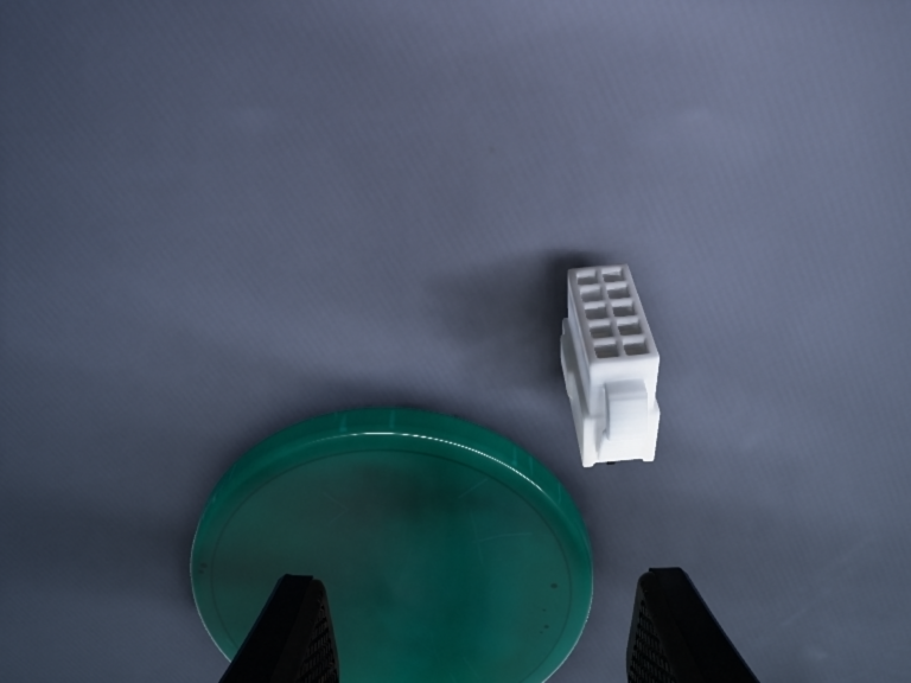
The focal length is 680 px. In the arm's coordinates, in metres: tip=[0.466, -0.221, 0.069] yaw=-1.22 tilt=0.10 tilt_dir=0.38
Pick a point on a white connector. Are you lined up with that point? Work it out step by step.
White connector: at (604, 369)
Where the gripper would land: (476, 465)
Gap right in the picture: about 0.018 m
Gap up in the picture: about 0.033 m
Picture right, in the arm's axes = (cos(yaw), sin(yaw)) = (cos(-1.22), sin(-1.22)) = (0.344, -0.939)
Picture up, in the arm's axes = (-sin(yaw), cos(yaw)) = (0.939, 0.344)
Move = gap right * picture right + gap up * picture up = 0.018 * (0.344, -0.939) + 0.033 * (0.939, 0.344) = (0.037, -0.006) m
Goal = tip + move = (0.466, -0.221) + (0.037, -0.006) = (0.503, -0.227) m
Length of the move = sqrt(0.037^2 + (-0.006)^2) = 0.037 m
Lined up (within 0.02 m)? 0.037 >= 0.02, so no
